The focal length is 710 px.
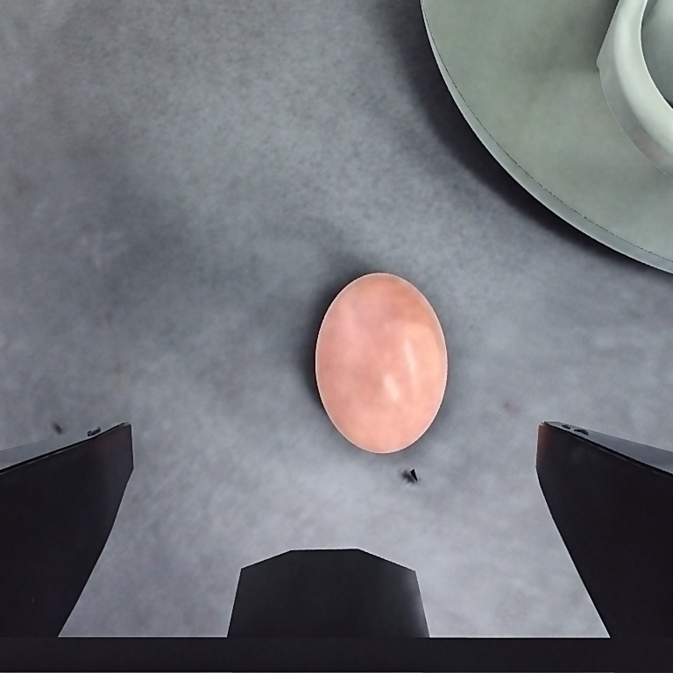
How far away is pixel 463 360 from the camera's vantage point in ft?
0.82

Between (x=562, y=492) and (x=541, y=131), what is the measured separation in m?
0.13

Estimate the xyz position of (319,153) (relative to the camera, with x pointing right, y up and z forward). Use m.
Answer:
(-0.007, 0.070, 0.272)

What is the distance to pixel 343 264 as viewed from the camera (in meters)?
0.26

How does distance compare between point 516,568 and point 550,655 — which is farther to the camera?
point 516,568

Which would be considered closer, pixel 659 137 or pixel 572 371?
pixel 659 137

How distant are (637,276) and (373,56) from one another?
0.438 ft

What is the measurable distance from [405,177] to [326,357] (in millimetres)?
90

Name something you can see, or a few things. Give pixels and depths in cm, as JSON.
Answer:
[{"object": "brown egg", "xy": [363, 369], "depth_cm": 20.7}]

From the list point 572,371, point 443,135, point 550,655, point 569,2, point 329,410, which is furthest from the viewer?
point 443,135

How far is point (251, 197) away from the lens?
26.7cm

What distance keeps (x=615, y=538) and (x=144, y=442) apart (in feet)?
0.58

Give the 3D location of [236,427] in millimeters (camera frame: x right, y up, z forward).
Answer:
(-34, -31, 243)

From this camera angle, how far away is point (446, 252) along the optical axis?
0.857 feet

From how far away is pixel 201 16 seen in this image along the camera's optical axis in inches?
11.34

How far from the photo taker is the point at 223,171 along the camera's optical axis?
26.9 cm

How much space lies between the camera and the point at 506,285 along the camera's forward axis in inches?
10.16

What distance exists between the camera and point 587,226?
230mm
